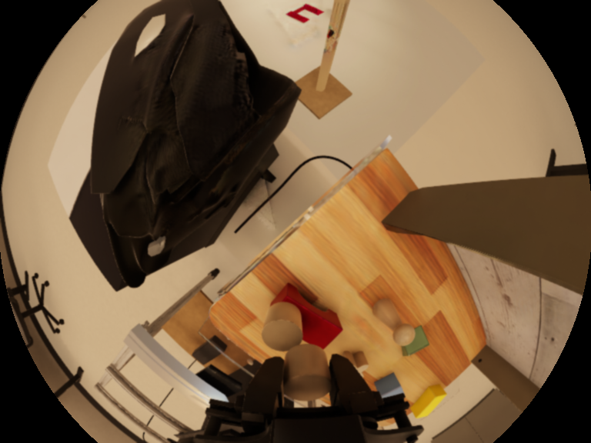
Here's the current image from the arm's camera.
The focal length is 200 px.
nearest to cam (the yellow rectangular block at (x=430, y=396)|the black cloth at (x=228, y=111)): The black cloth
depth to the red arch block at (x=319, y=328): 6 inches
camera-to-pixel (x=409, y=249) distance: 7 inches
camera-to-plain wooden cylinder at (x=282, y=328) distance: 5 inches
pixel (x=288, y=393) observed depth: 3 inches
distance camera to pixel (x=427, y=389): 8 inches
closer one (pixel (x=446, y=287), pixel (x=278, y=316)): Pixel (x=278, y=316)
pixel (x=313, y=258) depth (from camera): 7 inches
